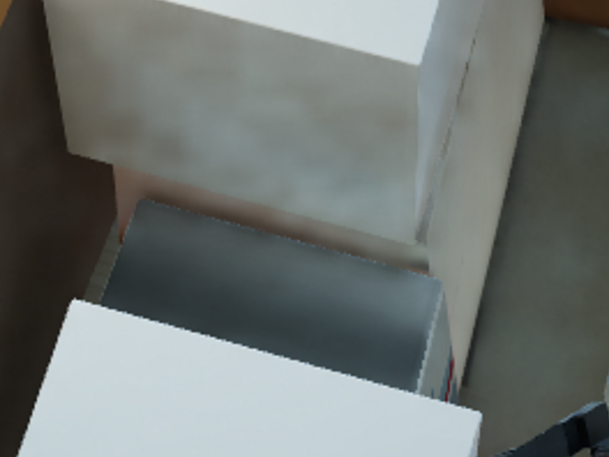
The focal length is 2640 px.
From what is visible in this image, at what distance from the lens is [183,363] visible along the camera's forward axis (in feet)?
4.722

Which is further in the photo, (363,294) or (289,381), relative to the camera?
(363,294)

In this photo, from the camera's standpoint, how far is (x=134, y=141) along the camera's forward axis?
1.715m

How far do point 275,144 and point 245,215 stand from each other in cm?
10.9

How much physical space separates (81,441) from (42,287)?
0.419 meters

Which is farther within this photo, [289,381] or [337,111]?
[337,111]

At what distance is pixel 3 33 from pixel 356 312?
0.316 m

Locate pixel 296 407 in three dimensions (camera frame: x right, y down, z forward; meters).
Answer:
(-0.004, 0.097, 1.426)

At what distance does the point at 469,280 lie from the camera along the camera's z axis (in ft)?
6.206

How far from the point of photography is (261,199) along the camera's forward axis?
5.671 ft

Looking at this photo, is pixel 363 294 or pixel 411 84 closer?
pixel 411 84

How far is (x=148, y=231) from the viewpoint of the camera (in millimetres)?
1761

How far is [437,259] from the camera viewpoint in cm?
176.4

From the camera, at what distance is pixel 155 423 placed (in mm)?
1421

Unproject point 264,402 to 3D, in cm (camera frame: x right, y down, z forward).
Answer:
(-2.2, 9.4, 142.7)

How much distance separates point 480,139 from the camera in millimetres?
1865

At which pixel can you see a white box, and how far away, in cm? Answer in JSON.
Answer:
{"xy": [462, 255], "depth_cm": 185.2}

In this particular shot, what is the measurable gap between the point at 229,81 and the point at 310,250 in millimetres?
180
